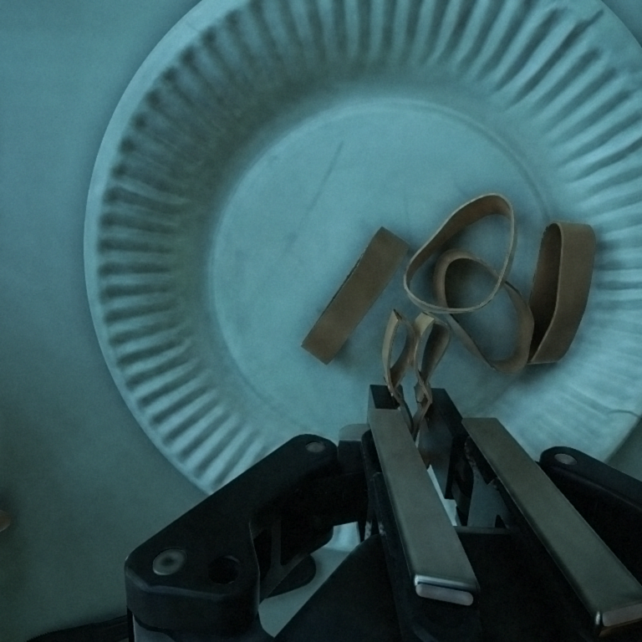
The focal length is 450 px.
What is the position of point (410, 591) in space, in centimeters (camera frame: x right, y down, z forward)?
(1.4, 4.2, 7.0)

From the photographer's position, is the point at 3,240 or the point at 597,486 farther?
the point at 3,240

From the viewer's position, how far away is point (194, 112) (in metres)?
0.155

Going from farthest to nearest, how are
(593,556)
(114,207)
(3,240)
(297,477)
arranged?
(3,240) → (114,207) → (297,477) → (593,556)

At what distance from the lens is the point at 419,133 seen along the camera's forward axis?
0.554 ft

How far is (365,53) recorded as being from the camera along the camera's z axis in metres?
0.157

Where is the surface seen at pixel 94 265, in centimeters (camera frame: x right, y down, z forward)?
(-8.2, -2.0, 16.3)

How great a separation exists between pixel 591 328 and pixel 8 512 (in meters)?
0.271

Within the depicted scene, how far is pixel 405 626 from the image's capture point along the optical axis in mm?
67

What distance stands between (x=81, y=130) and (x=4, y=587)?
21.9cm

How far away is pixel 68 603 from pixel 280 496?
198 mm

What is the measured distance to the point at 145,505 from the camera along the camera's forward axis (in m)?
0.212

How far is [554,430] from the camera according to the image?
0.186 meters

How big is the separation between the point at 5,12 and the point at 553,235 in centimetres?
21.8

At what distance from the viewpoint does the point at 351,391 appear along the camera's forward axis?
0.193m

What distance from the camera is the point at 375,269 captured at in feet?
0.536

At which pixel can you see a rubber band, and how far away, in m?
[328,337], 0.172 m

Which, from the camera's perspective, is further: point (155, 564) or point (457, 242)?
point (457, 242)
